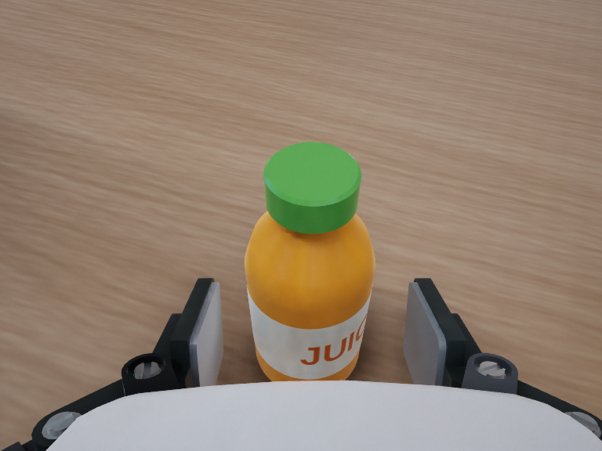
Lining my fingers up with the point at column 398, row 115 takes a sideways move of 6.0 cm to the right.
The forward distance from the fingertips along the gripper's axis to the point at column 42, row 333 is 2.0 cm.
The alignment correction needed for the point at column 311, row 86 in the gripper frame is 0.3 cm to the right and 6.7 cm up.
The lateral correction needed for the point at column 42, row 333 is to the left.
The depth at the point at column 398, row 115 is 31.0 cm.
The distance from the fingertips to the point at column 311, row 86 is 21.0 cm.
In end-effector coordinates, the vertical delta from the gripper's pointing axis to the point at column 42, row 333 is 2.2 cm down.
